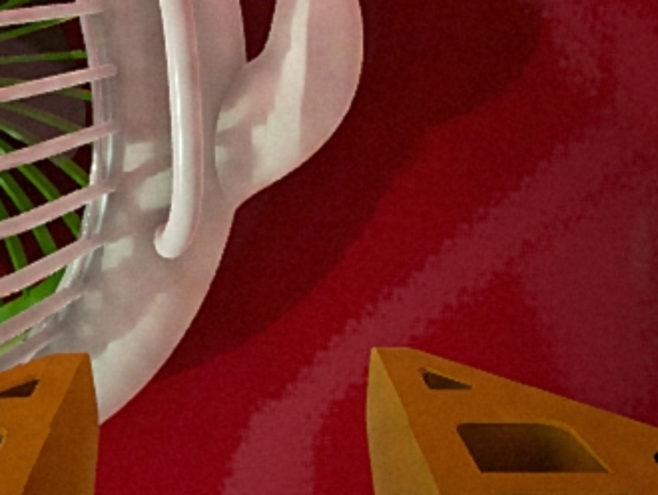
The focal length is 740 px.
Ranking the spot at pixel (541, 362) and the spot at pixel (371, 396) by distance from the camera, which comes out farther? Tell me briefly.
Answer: The spot at pixel (541, 362), I'd say.
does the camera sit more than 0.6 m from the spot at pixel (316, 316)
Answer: no
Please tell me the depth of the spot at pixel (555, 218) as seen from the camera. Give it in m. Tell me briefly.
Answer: Looks like 0.230 m.
